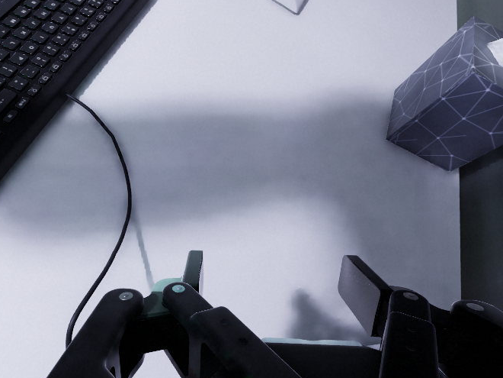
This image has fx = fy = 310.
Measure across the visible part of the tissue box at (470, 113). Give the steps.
True size ≈ 14.6 cm
Edges: (423, 63), (500, 145)
Size in the image = √((500 − 423)² + (145 − 63)²) = 112 px
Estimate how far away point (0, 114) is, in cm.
30.0
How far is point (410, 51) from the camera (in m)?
0.53
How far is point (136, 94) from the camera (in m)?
0.37
